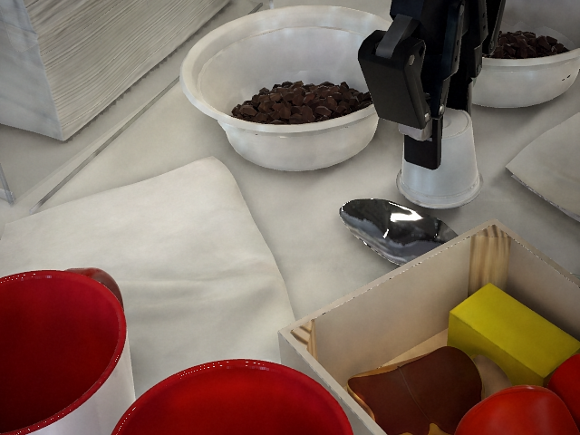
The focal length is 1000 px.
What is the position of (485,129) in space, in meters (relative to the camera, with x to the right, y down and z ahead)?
(0.131, -0.059, 0.672)

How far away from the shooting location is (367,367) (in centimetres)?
50.5

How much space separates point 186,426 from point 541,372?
0.175 meters

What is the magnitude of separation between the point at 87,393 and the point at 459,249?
0.210 metres

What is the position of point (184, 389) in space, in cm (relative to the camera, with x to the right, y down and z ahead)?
(-4.0, 6.4, 37.6)

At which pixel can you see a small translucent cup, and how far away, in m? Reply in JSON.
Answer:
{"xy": [456, 188], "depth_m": 0.585}

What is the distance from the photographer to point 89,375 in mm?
450

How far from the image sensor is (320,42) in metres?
0.712

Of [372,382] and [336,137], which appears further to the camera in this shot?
[336,137]

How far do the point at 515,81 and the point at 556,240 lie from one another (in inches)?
5.03

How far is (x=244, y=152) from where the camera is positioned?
0.654m

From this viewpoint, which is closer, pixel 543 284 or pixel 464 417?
pixel 464 417

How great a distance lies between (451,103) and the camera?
588 millimetres

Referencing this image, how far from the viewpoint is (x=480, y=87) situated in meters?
0.672

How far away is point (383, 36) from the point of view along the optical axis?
0.496 m

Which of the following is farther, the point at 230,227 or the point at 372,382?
the point at 230,227

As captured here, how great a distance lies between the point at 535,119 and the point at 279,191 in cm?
18.3

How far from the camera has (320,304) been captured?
1.822 ft
